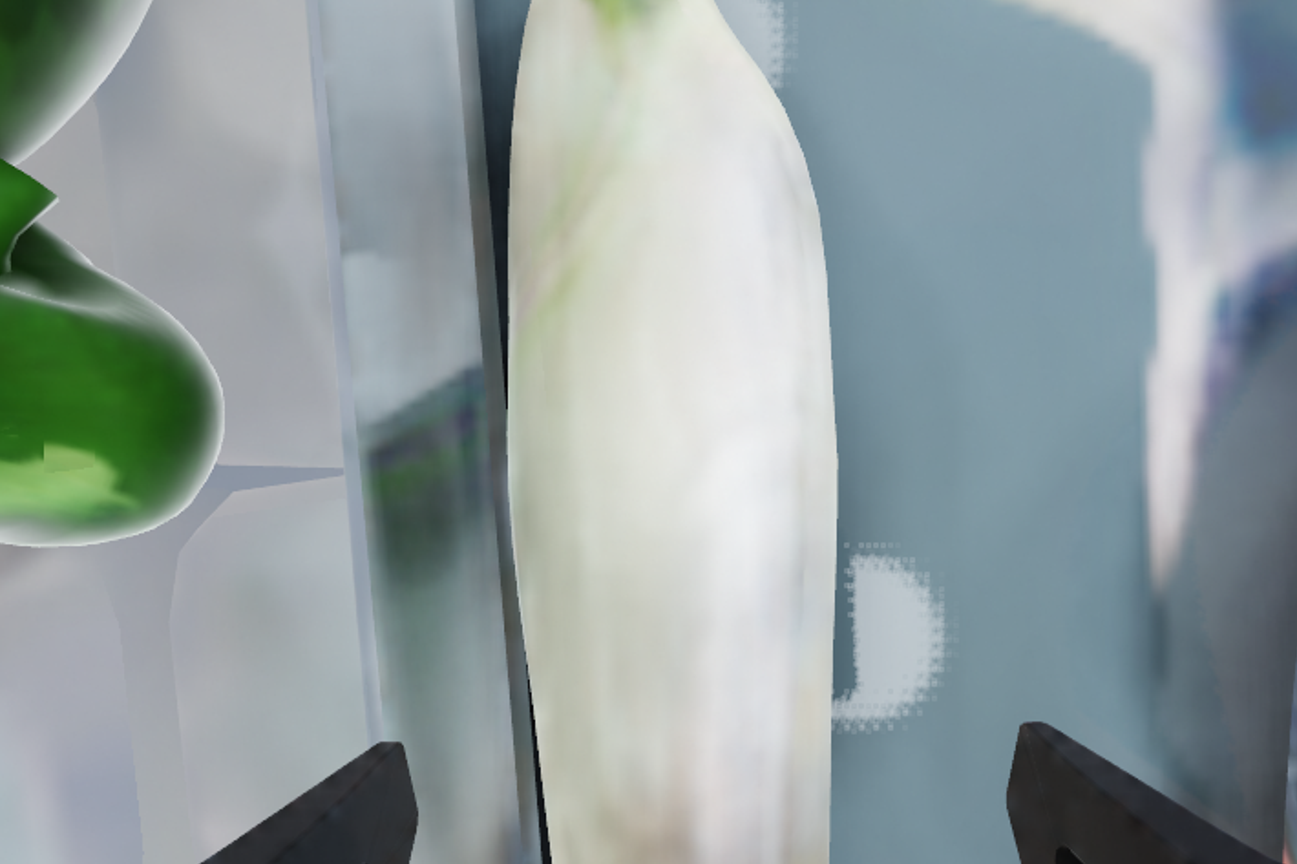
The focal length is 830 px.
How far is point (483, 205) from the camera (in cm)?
17.0
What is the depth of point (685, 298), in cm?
13.7
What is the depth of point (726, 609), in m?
0.136
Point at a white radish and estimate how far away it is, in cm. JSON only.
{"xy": [618, 351], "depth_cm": 14.1}
